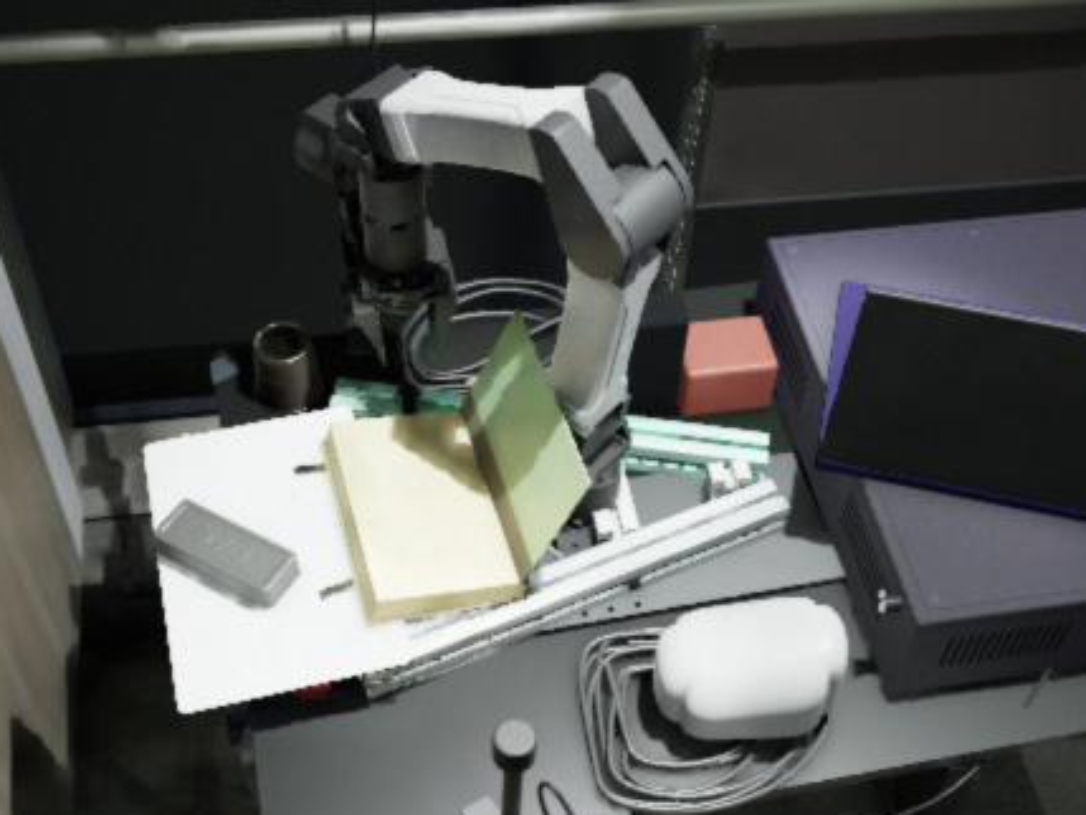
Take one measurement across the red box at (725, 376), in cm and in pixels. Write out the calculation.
Real span ~ 9.5 cm
Opposite edges: (719, 319), (730, 412)
Apparent span = sqrt((730 - 719)**2 + (412 - 319)**2) = 94 px
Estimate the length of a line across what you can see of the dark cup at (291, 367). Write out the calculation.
Real span ~ 6.2 cm
Opposite edges: (255, 369), (318, 366)
Apparent span = sqrt((318 - 255)**2 + (369 - 366)**2) = 63 px
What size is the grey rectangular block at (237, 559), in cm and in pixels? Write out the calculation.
Real span ~ 13.1 cm
Opposite edges: (162, 522), (290, 586)
Apparent span = sqrt((290 - 162)**2 + (586 - 522)**2) = 143 px
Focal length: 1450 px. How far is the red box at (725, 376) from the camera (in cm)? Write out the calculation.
Distance = focal length * real span / apparent span = 1450 * 9.5 / 94 = 146.5 cm
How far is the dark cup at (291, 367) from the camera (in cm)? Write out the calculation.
Distance = focal length * real span / apparent span = 1450 * 6.2 / 63 = 142.7 cm
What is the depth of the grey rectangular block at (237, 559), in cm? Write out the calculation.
Distance = focal length * real span / apparent span = 1450 * 13.1 / 143 = 132.8 cm
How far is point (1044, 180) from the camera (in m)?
2.571
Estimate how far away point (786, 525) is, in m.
1.400
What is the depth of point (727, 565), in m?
1.367
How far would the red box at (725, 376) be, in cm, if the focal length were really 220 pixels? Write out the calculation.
Distance = focal length * real span / apparent span = 220 * 9.5 / 94 = 22.2 cm
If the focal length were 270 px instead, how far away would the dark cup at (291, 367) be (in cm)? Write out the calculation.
Distance = focal length * real span / apparent span = 270 * 6.2 / 63 = 26.6 cm
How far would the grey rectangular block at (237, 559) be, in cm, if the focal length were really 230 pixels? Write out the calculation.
Distance = focal length * real span / apparent span = 230 * 13.1 / 143 = 21.1 cm
